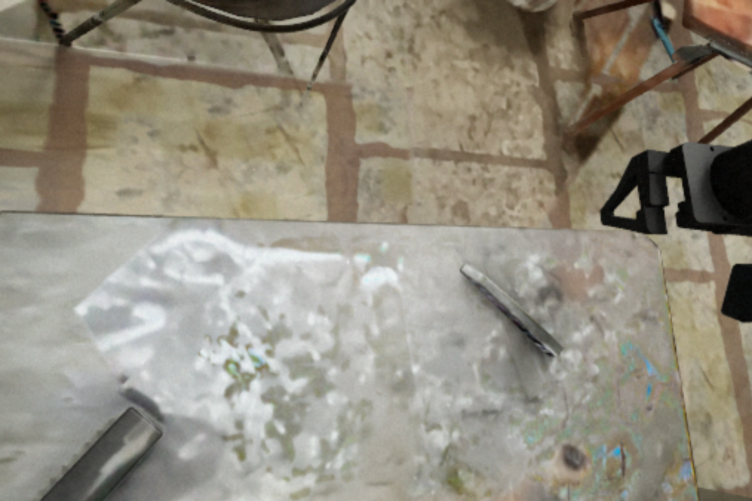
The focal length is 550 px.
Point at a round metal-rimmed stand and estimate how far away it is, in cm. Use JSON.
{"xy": [325, 18], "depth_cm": 85.6}
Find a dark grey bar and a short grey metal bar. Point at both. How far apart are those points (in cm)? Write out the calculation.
Dark grey bar: pixel (131, 427), depth: about 45.0 cm
Short grey metal bar: pixel (543, 341), depth: about 61.9 cm
Offset in the image plane: about 38.7 cm
Depth offset = 61.9 - 45.0 = 16.9 cm
Total distance = sqrt(offset in the image plane^2 + depth offset^2) = sqrt(38.7^2 + 16.9^2) = 42.2 cm
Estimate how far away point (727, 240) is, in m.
1.854
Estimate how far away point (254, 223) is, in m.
0.552
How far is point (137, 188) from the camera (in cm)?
126.2
